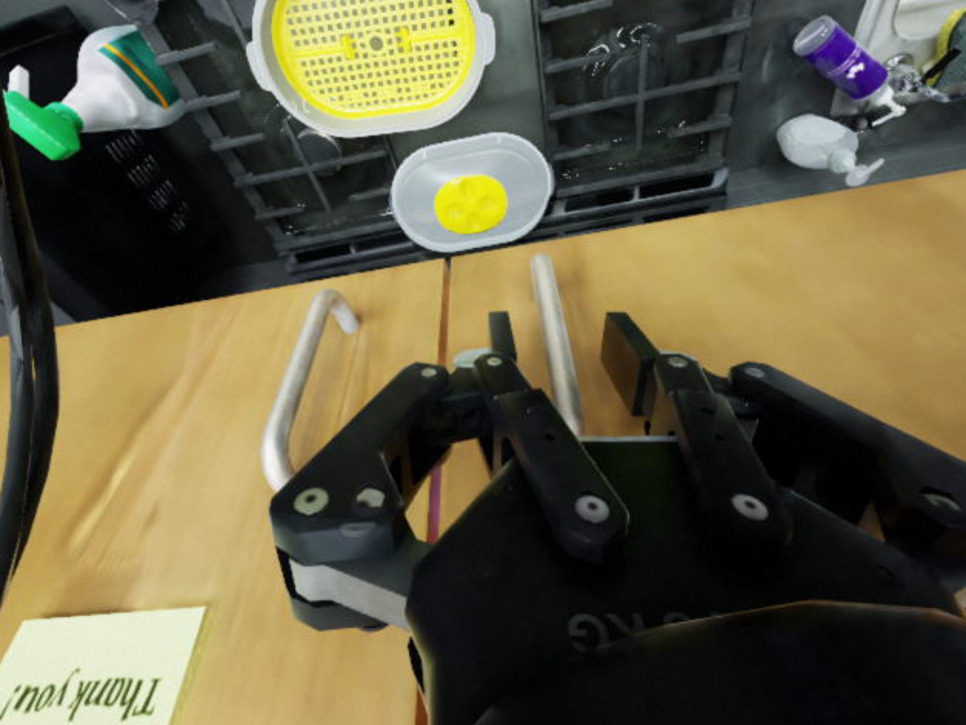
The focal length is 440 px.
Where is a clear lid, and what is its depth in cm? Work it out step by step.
Pixel: (433, 174)
Endpoints: (391, 207), (553, 177)
Size in pixels = √((553 − 391)² + (207 − 177)²) = 165 px
Physical size ≈ 24.9 cm
Distance from the camera = focal length × physical size ÷ size in pixels = 440 × 24.9 ÷ 165 = 66.4 cm
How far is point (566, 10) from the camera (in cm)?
51.1
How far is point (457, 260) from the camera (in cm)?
26.4
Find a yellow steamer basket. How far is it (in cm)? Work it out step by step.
Pixel: (285, 45)
Endpoints: (275, 51), (473, 25)
Size in pixels = √((473 − 275)² + (51 − 25)²) = 200 px
Physical size ≈ 23.7 cm
Distance from the camera = focal length × physical size ÷ size in pixels = 440 × 23.7 ÷ 200 = 52.1 cm
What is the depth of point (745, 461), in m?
0.080
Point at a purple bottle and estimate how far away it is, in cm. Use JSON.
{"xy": [840, 53], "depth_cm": 59.1}
